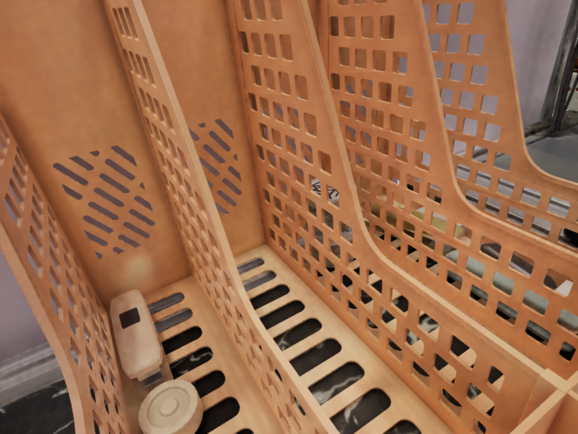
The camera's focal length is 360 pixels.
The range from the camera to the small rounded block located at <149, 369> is 23 centimeters.
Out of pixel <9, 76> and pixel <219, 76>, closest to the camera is pixel <9, 76>.
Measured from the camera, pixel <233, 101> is 29 centimeters away.
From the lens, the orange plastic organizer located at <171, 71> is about 26 centimeters away.
